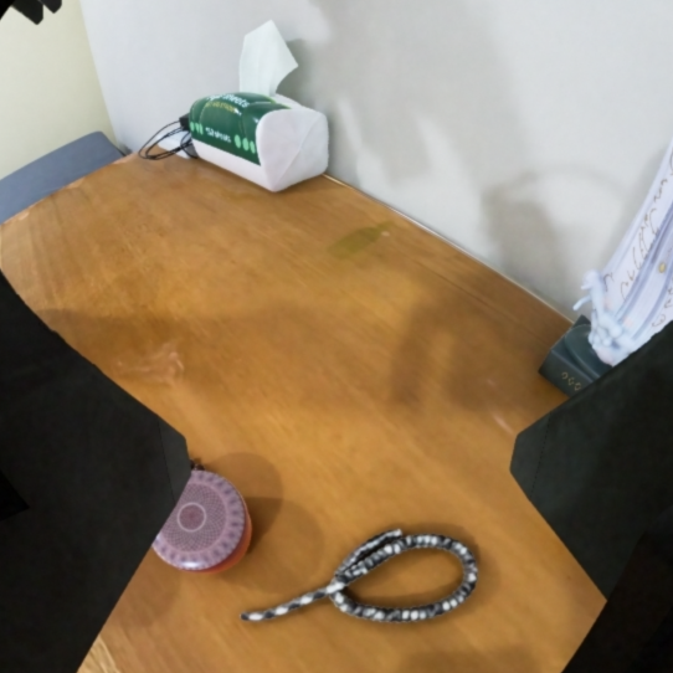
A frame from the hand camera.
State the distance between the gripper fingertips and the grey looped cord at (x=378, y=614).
~0.169m
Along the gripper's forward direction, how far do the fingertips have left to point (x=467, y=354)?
~0.231m
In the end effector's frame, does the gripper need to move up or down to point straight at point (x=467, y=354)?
down
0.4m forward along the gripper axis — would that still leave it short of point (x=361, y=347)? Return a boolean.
false
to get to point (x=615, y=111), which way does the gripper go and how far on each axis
0.212m right, 0.165m up, 0.170m forward
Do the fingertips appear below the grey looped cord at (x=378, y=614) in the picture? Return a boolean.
false
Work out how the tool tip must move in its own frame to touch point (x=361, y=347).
0.019m right, 0.040m down, 0.242m forward
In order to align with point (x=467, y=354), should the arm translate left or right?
right
